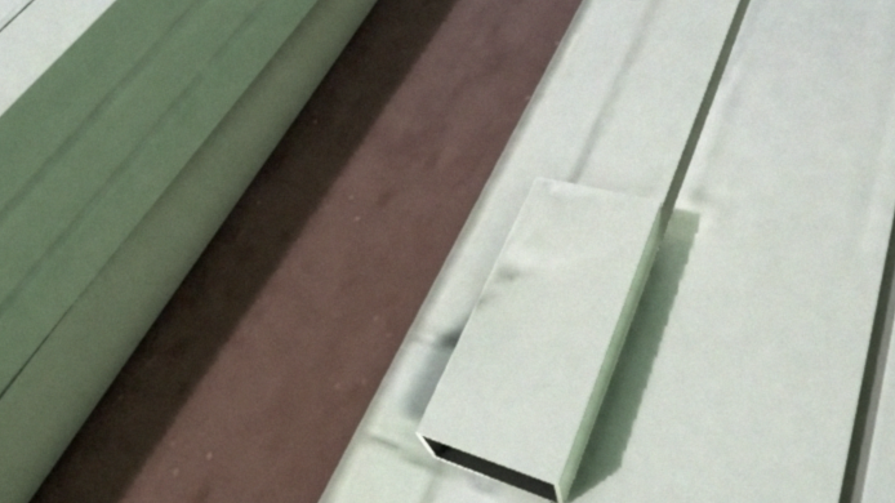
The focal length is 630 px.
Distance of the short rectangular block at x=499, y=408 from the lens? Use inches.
6.5
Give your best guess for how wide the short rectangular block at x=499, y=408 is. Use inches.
1.7
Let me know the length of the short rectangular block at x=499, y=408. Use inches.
3.6
